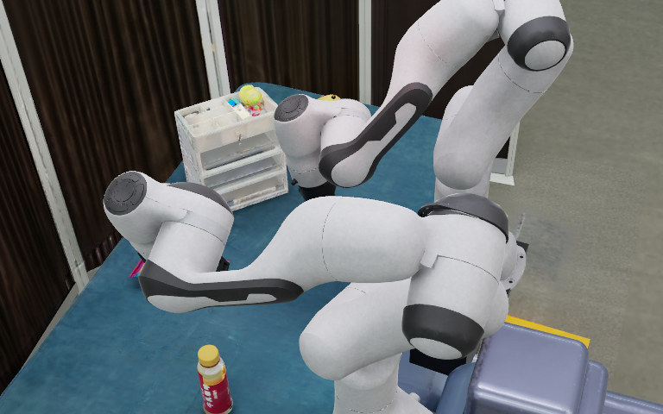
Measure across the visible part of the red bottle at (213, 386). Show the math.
True size ≈ 5.2 cm
Edge pixels: (201, 390), (228, 383)
Size in pixels = √((228 − 201)² + (390 − 383)²) = 28 px
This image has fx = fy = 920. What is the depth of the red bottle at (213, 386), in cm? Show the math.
Distance = focal length × true size / size in pixels = 920 × 5.2 / 28 = 170.9 cm
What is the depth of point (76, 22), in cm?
240.2
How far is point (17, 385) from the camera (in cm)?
181.7
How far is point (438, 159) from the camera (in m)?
1.719
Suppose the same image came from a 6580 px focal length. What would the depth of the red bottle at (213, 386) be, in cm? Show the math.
Distance = focal length × true size / size in pixels = 6580 × 5.2 / 28 = 1222.0 cm
